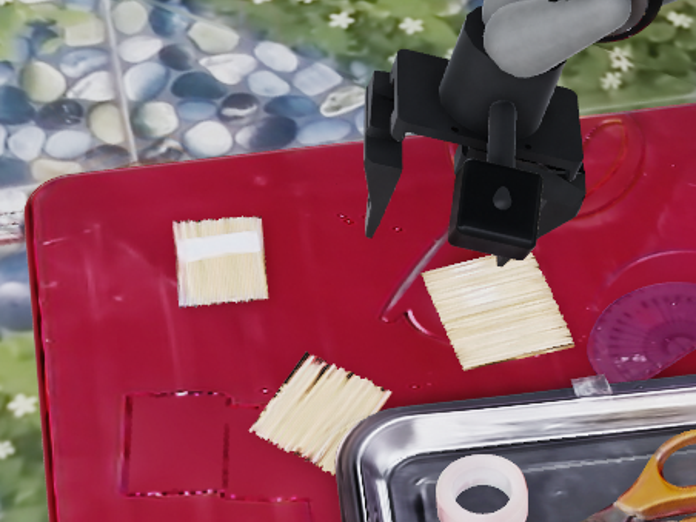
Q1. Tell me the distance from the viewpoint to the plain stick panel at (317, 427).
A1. The camera is 1.30 m from the plain stick panel at (317, 427).

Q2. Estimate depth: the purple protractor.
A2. 1.34 m, roughly.

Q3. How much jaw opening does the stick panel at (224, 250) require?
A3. 0.05 m, roughly.

